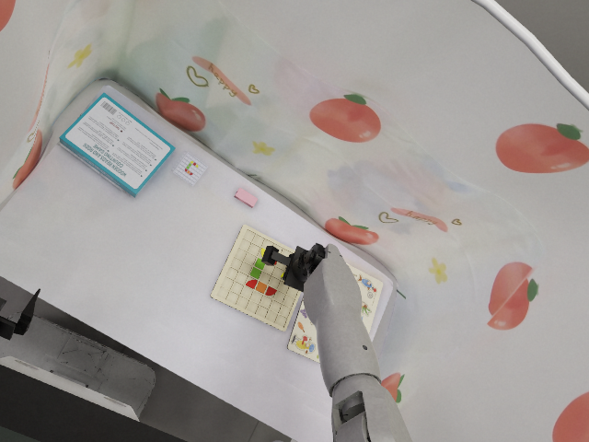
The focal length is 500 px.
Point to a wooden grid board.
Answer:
(229, 280)

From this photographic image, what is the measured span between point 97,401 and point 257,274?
0.754 metres

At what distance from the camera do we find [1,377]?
0.238 m

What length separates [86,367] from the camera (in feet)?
5.188

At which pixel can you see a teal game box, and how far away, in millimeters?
[108,144], 1222 millimeters

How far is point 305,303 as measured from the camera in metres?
1.040

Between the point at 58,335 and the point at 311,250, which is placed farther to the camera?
the point at 58,335

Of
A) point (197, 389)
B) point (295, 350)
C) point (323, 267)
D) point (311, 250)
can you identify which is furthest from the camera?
point (197, 389)

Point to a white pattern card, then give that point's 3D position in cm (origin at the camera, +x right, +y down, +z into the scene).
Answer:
(195, 170), at (-26.3, -13.3, 132.5)

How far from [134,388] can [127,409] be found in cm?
106.8

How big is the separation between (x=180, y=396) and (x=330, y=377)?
1204 mm

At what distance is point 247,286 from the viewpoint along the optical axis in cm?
130.4

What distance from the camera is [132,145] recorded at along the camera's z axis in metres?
1.244

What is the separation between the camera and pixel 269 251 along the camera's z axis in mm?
1197

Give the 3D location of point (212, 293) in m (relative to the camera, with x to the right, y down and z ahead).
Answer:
(-0.209, 0.184, 1.267)

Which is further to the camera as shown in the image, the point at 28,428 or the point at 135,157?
the point at 135,157

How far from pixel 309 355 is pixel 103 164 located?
0.717m

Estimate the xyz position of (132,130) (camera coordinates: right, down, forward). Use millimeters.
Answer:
(-407, -227, 1251)

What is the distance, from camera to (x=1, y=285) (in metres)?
1.751

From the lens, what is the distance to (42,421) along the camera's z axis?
0.225 m
